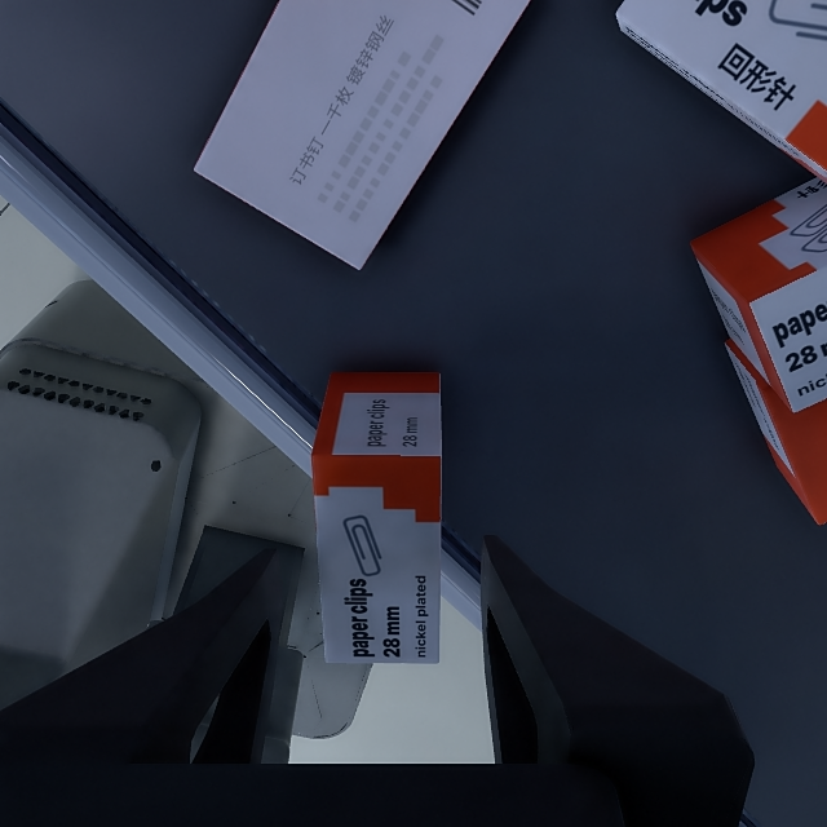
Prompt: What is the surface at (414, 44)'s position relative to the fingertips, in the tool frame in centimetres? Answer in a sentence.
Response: In the tool frame, the surface at (414, 44) is offset from the fingertips by 0.7 centimetres right, 9.3 centimetres up and 2.5 centimetres forward.

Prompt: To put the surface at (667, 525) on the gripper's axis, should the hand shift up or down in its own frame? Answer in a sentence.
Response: In gripper coordinates, the vertical direction toward the surface at (667, 525) is down.

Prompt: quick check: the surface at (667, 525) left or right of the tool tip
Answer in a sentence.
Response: Relative to the end effector, the surface at (667, 525) falls on the right.

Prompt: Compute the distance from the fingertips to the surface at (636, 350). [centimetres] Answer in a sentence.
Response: The surface at (636, 350) is located 7.4 centimetres from the end effector's fingertips.

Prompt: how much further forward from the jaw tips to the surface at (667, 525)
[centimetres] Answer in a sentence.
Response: To be level with the surface at (667, 525), the gripper must still advance 3.8 centimetres.

